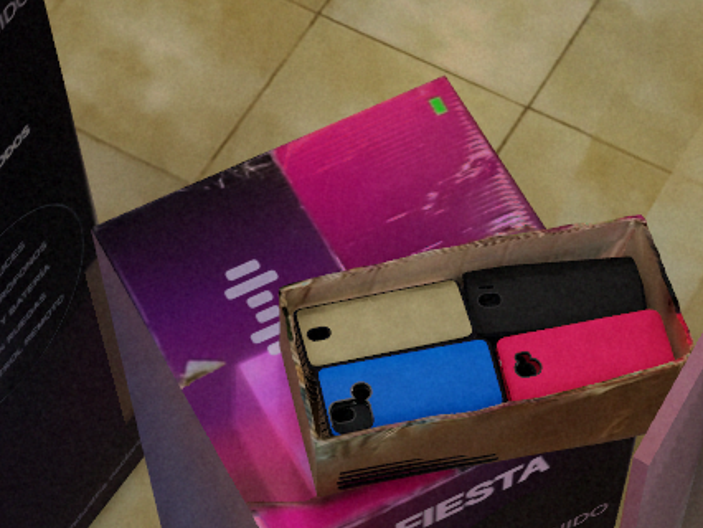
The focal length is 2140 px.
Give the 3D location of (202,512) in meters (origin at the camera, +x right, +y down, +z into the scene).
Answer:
(-0.166, 0.276, 2.361)

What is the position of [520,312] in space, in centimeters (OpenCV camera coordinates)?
(15.9, 4.6, 201.8)

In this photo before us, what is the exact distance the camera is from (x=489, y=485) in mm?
2091

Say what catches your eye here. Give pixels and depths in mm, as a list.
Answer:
- open brown cardboard box [616, 408]: 1977 mm

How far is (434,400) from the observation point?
1940 millimetres

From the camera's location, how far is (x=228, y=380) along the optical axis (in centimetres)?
208.9

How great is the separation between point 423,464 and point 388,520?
76 mm

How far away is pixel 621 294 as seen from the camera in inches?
79.73

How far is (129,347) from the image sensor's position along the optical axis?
2.317 metres

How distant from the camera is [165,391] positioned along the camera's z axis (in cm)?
220.0

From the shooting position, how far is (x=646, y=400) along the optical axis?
6.492 ft

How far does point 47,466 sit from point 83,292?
295mm

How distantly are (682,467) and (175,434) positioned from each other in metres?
0.898

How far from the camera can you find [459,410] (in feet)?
6.357

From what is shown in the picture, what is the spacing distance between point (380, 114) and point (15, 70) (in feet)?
1.262
